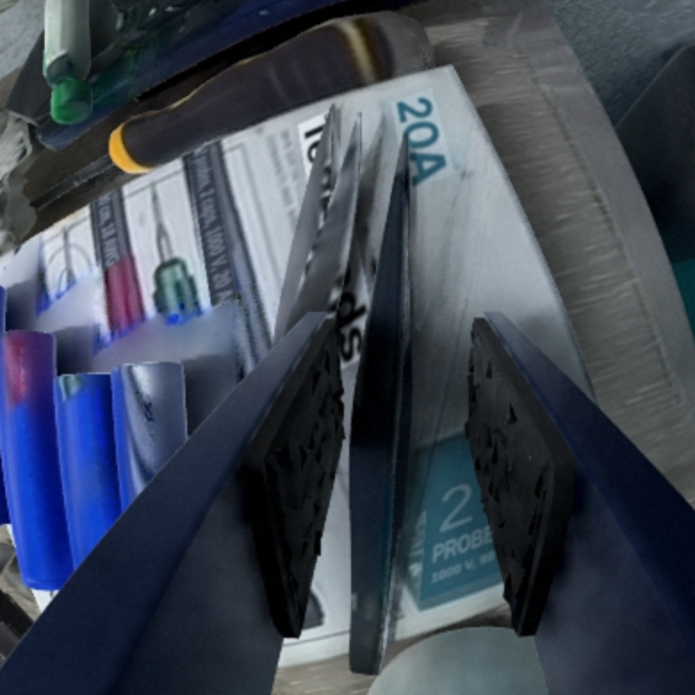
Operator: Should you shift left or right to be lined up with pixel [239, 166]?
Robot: left
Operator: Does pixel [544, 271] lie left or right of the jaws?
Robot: right
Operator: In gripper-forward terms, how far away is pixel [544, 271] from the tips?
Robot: roughly 2 cm
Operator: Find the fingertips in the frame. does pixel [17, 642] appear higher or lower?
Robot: lower
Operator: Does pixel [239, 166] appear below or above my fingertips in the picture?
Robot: above
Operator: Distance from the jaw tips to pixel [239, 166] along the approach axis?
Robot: roughly 3 cm
